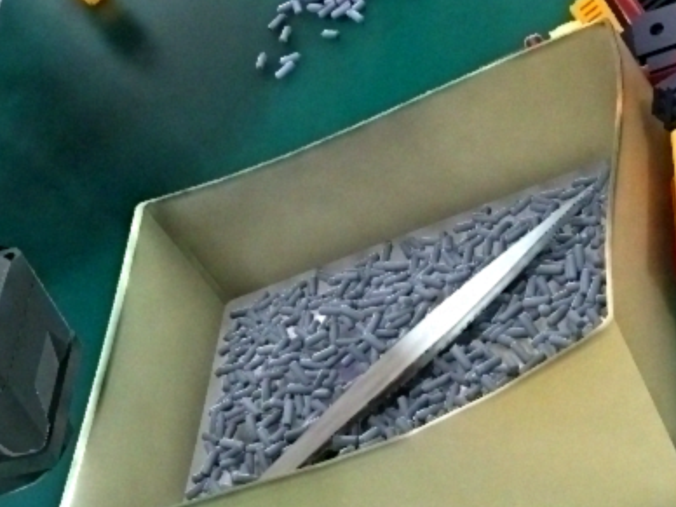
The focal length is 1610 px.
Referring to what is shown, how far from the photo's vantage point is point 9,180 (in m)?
0.57

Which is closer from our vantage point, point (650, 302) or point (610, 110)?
point (650, 302)

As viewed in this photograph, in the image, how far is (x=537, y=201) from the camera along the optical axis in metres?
0.40

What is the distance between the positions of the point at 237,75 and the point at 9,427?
322 millimetres

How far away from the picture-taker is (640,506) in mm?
314

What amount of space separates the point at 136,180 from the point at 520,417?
24.2 centimetres

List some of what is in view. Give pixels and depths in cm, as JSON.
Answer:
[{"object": "long thin strip", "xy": [310, 443], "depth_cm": 37.1}]

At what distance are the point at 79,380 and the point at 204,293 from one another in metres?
0.05

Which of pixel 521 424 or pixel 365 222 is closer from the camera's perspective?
pixel 521 424

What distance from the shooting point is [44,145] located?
57.8 cm

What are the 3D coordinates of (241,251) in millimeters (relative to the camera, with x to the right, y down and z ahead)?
(-26, 0, 427)

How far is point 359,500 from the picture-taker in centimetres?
32.6

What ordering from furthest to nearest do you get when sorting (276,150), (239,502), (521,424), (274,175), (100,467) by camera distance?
(276,150) > (274,175) > (100,467) > (239,502) > (521,424)

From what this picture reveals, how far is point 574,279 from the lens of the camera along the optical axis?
0.37m

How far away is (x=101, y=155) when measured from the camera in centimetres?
54.9

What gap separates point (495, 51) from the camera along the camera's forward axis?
464 mm

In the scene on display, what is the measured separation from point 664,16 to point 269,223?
0.11 meters

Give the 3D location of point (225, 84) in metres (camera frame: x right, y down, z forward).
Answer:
(-0.037, -0.056, 0.537)
